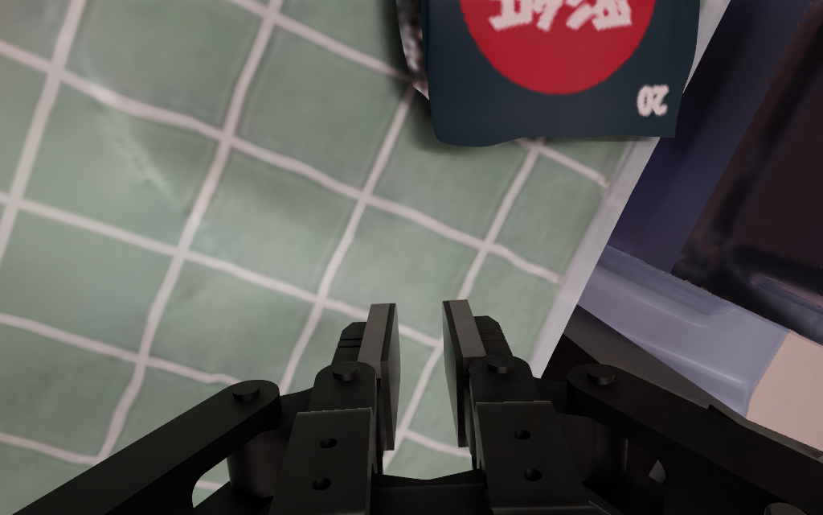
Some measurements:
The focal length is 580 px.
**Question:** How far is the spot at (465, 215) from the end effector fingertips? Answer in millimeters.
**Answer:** about 65mm

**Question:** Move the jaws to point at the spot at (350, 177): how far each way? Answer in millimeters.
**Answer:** left: 23mm and up: 37mm

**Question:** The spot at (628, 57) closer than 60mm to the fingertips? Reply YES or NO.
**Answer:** NO

